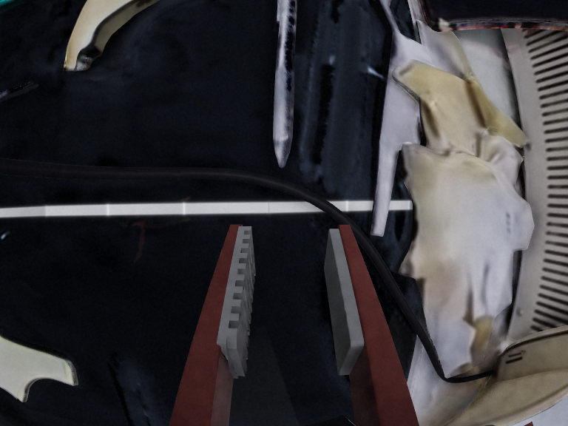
farther item, the point at (343,321) vs the point at (342,188)	point at (342,188)
the black cable located at (214,173) depth estimate (centimetres)	13.2
camera-to-point at (312,250) distance (centimetres)	15.4
deeper of the slim pointed pen located at (281,143) and the pale irregular scrap located at (402,107)	pale irregular scrap
est. distance the point at (340,392) to the black cable located at (214,173) (centimetres)	16.6
sensor-to-point at (526,36) distance (centimetres)	15.3
